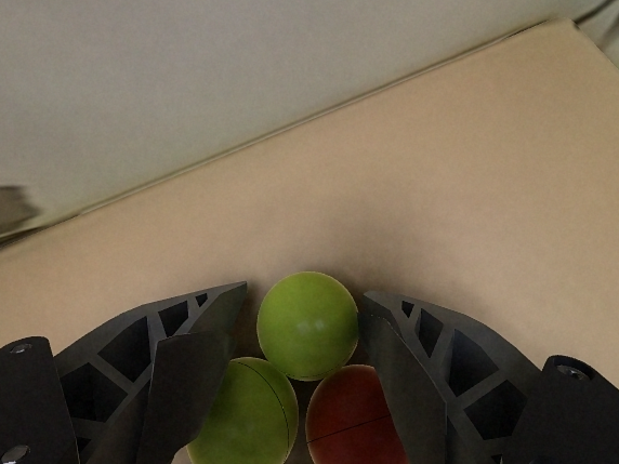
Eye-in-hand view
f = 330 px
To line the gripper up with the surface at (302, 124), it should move 0.1 inches to the left and 2.5 inches up.
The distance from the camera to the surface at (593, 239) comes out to 5.5 inches.
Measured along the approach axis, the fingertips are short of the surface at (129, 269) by 0.7 inches.
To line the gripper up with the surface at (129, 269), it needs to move 2.8 inches to the left.
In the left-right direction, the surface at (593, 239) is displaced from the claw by 4.8 inches to the right.
